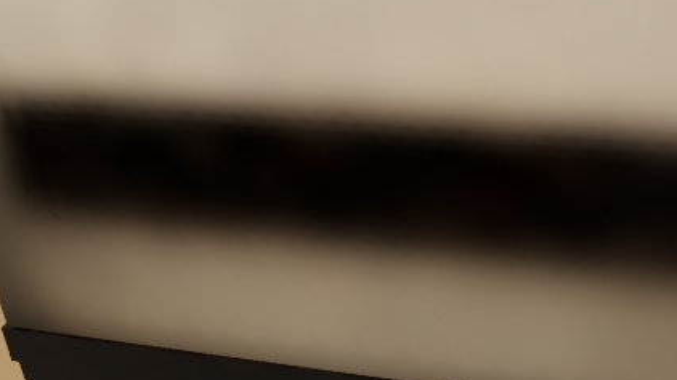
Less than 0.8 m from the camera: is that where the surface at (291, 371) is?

No.

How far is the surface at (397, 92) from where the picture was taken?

1.57 m.

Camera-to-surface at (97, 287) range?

2.05 m.

